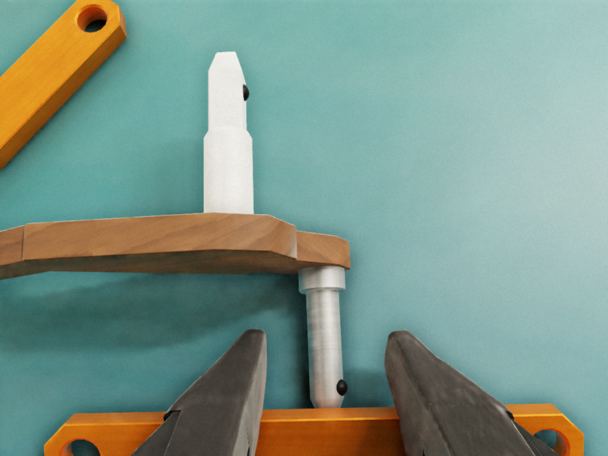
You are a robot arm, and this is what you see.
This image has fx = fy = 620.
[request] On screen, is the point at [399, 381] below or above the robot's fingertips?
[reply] below
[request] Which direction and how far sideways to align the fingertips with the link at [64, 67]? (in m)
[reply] 0.063 metres left
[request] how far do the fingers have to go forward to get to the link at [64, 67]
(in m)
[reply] 0.060 metres
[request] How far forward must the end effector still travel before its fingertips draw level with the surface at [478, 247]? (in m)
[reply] 0.024 metres
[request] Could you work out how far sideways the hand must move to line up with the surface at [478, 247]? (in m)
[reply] 0.035 metres right
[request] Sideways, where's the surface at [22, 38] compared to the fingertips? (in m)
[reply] 0.078 metres left
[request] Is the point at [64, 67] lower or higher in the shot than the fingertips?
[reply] higher
